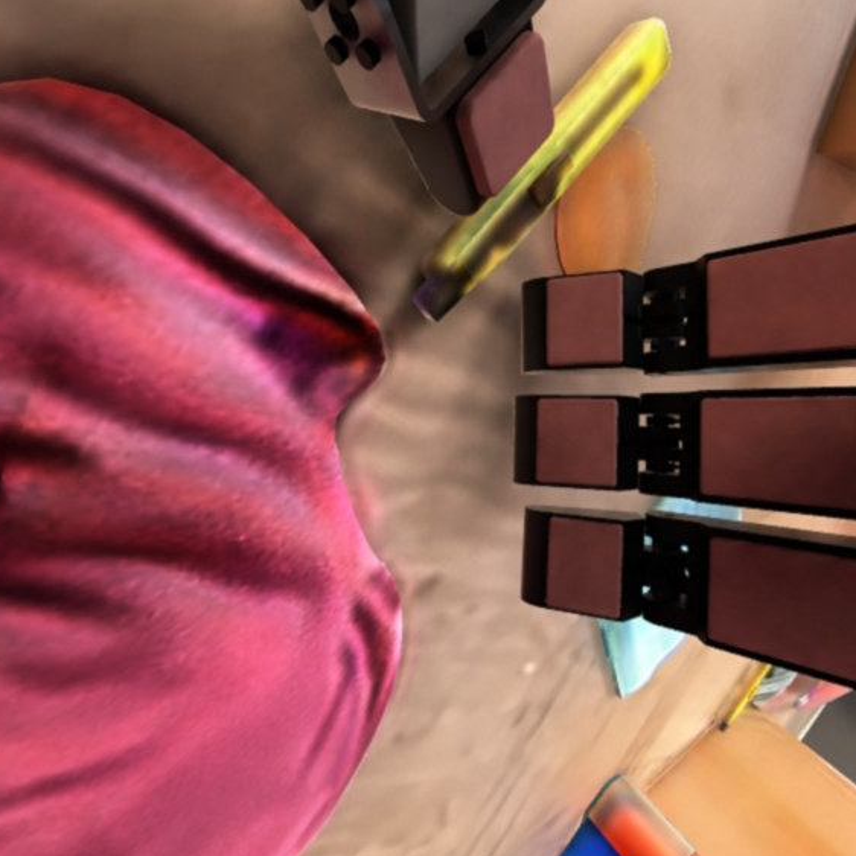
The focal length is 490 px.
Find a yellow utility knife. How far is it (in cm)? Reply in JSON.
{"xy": [524, 204], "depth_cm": 12.6}
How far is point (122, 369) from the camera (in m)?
0.079
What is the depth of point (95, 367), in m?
0.077
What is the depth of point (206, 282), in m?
0.089
